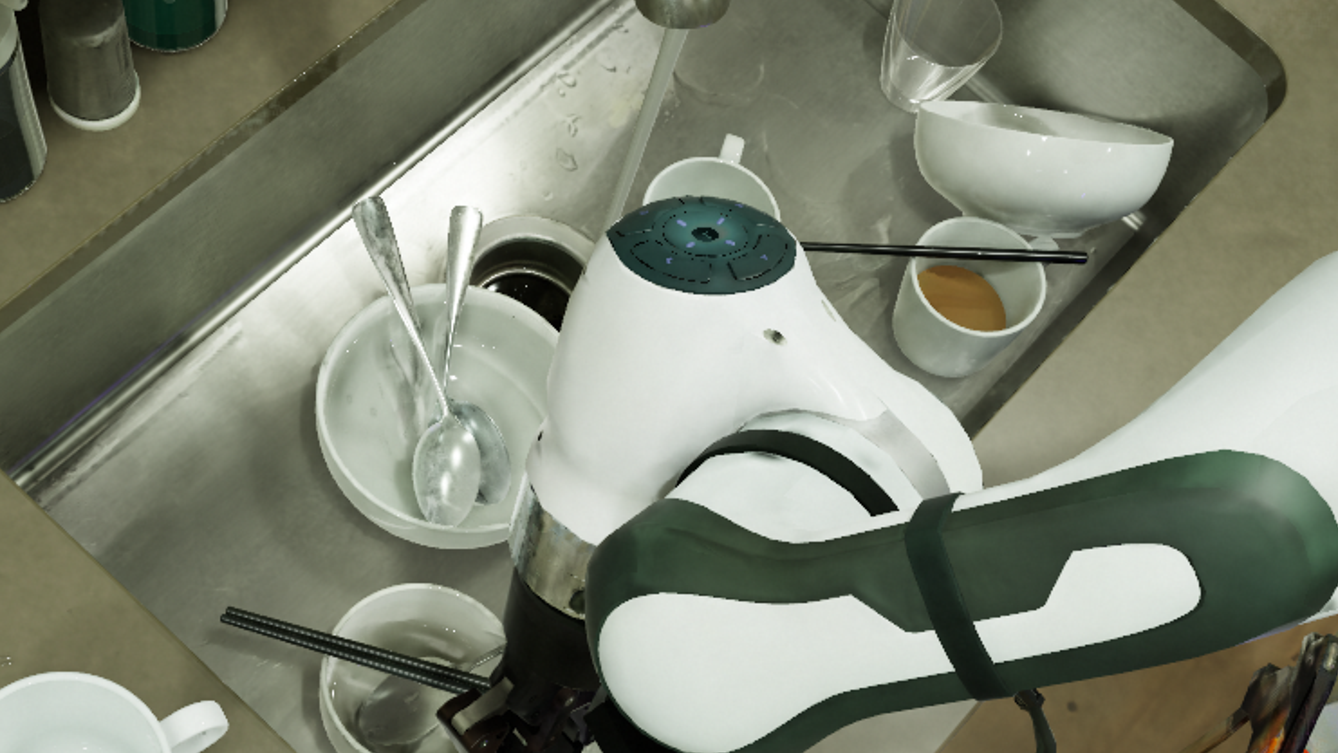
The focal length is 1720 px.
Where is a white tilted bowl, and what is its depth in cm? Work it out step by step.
Pixel: (961, 158)
Opposite edges: (915, 153), (1155, 190)
Size in pixels = √((1155 - 915)² + (190 - 153)²) = 243 px
Actual size ≈ 15.2 cm
Distance from the camera = focal length × actual size / size in pixels = 1720 × 15.2 / 243 = 107.6 cm
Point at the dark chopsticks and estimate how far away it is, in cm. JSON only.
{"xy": [273, 634], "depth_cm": 92.3}
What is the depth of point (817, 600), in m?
0.55
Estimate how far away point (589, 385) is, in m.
0.65
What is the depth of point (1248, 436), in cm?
47.6
